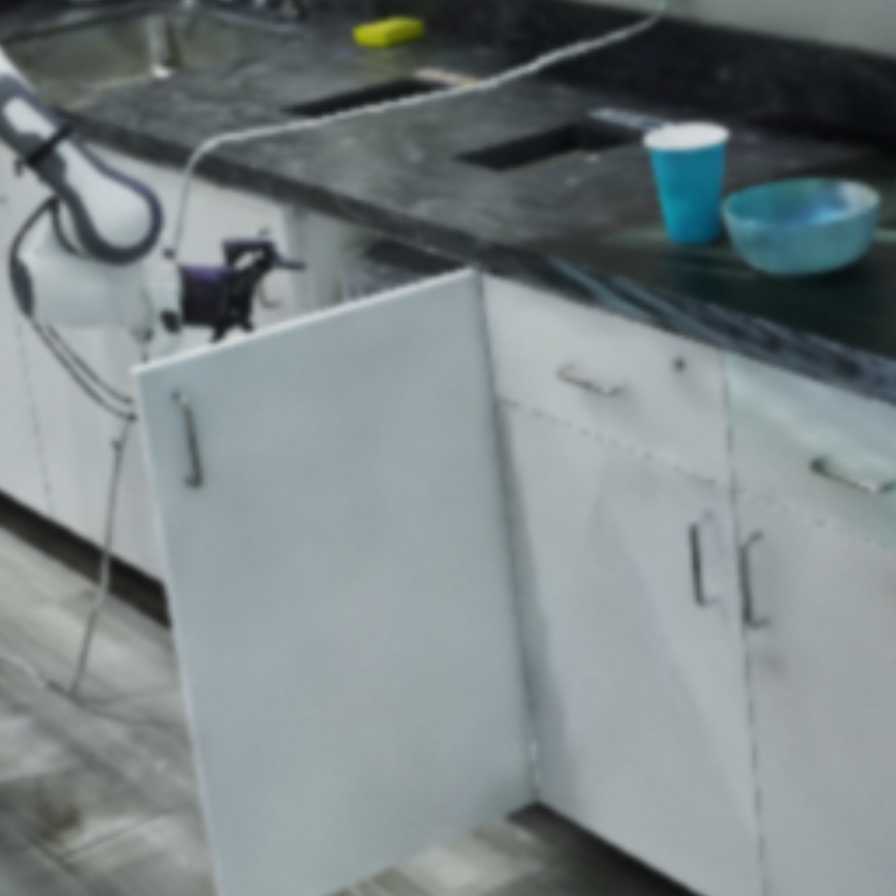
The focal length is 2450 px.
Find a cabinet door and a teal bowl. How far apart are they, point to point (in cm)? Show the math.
Cabinet door: at (309, 505), depth ~ 282.0 cm
Teal bowl: at (810, 208), depth ~ 274.1 cm
Difference in the image plane ~ 66.8 cm
Depth difference = 282.0 - 274.1 = 7.9 cm
Total distance = sqrt(difference in the image plane**2 + depth difference**2) = sqrt(66.8**2 + 7.9**2) = 67.3 cm
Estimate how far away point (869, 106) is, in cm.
317.6
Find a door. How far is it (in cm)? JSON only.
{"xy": [638, 729], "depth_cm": 290.4}
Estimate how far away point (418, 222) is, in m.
2.957
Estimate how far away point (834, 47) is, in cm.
319.7
